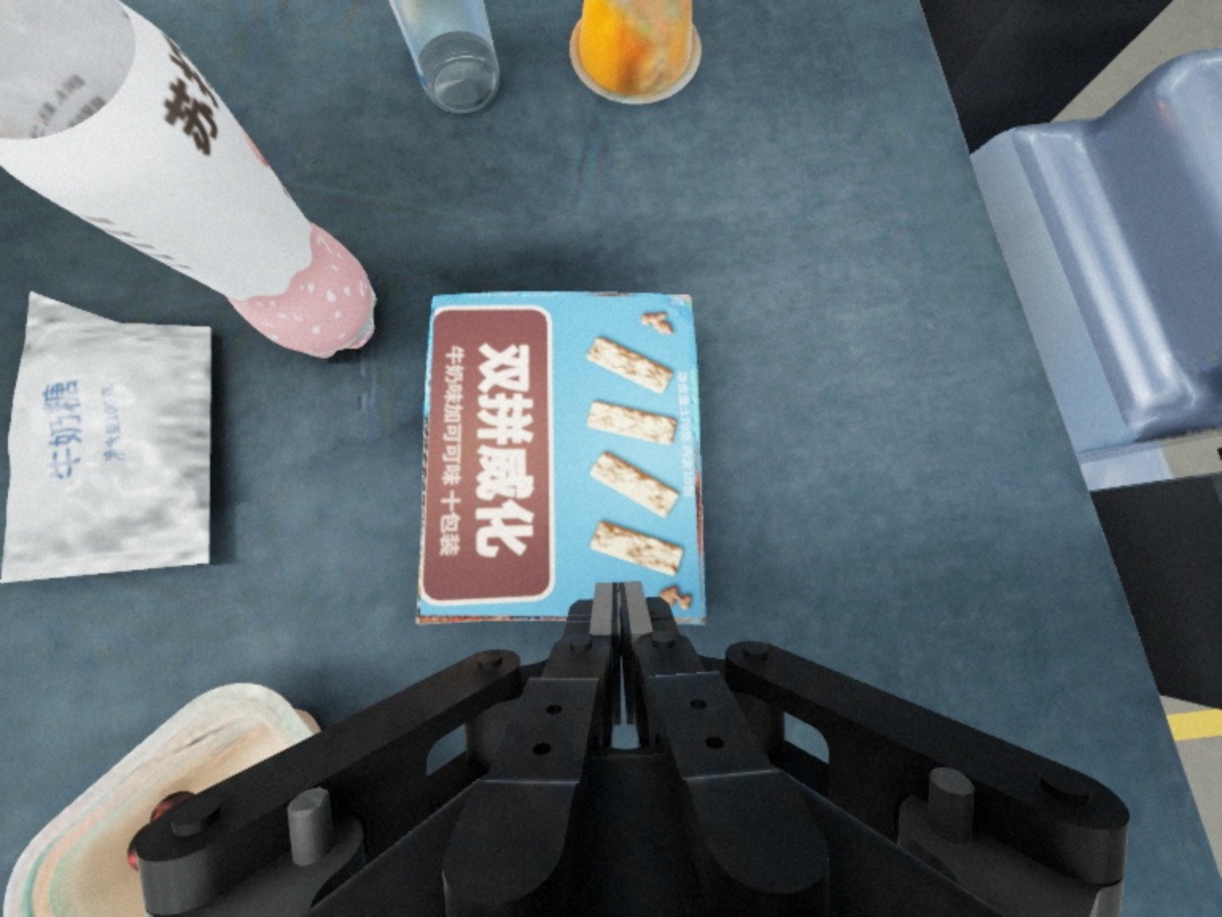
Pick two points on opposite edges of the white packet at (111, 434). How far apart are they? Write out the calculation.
Real size ≈ 14.1 cm
Edges: (104, 572), (118, 323)
Apparent size = √((118 − 104)² + (572 − 323)²) = 249 px
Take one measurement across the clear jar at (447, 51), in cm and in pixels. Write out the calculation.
Real size ≈ 5.0 cm
Edges: (413, 60), (493, 41)
Apparent size = √((493 − 413)² + (60 − 41)²) = 82 px
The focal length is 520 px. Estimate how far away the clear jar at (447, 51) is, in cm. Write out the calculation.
Depth = focal length × real size ÷ apparent size = 520 × 5.0 ÷ 82 = 31.7 cm
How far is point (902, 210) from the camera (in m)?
0.34
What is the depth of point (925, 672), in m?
0.28
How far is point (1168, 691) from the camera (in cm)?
34.7
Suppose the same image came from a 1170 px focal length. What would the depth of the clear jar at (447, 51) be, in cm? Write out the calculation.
Depth = focal length × real size ÷ apparent size = 1170 × 5.0 ÷ 82 = 71.3 cm
